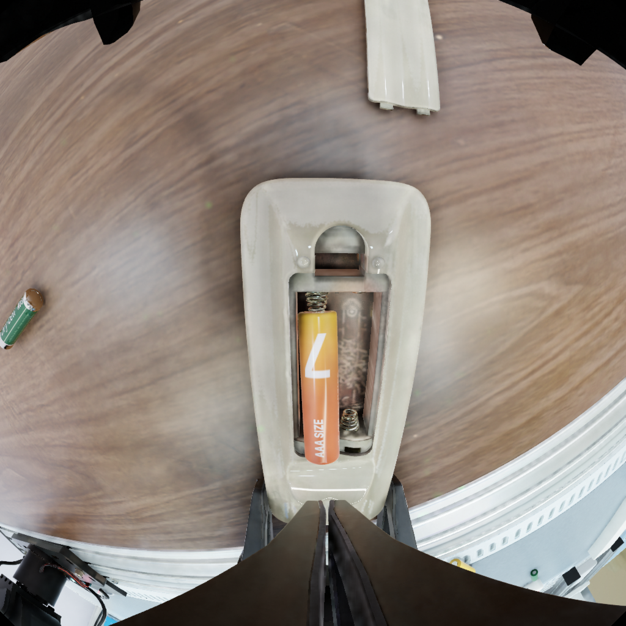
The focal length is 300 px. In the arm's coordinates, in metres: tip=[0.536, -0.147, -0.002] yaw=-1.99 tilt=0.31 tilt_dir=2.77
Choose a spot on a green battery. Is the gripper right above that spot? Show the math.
Green battery: pixel (11, 325)
Where the gripper would land: (322, 470)
Gap right in the picture ≈ -0.138 m
Gap up in the picture ≈ 0.047 m
Picture right, in the arm's axes = (cos(yaw), sin(yaw)) = (cos(-1.99), sin(-1.99)) = (-0.407, -0.913)
Picture up, in the arm's axes = (-sin(yaw), cos(yaw)) = (0.913, -0.407)
Move = gap right * picture right + gap up * picture up = -0.138 * (-0.407, -0.913) + 0.047 * (0.913, -0.407) = (0.099, 0.107) m
Target = tip + move = (0.536, -0.147) + (0.099, 0.107) = (0.635, -0.040) m
Length of the move = sqrt(0.099^2 + 0.107^2) = 0.146 m
Lined up (within 0.02 m)? 0.146 >= 0.02, so no
